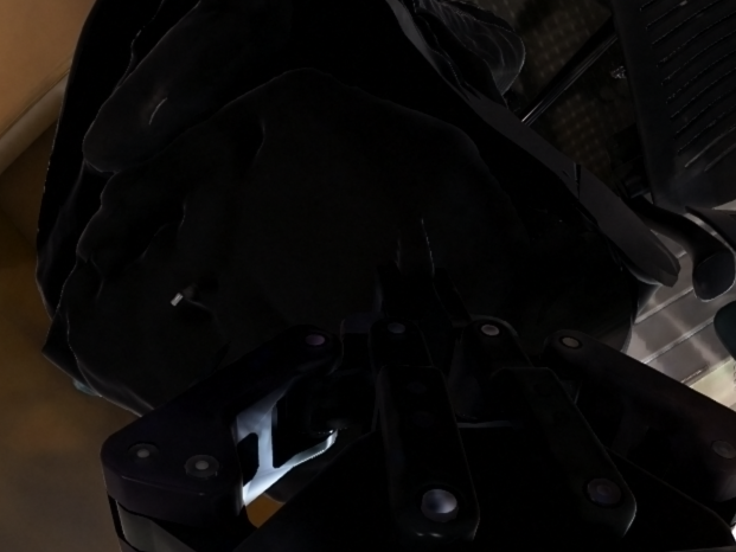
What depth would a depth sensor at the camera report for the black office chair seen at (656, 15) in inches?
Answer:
22.8in
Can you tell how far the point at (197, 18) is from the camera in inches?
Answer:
7.2in
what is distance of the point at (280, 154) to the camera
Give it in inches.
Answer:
7.5in
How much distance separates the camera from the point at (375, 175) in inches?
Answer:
6.9in
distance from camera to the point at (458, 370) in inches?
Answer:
5.4in
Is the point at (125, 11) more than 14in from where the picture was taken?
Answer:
no
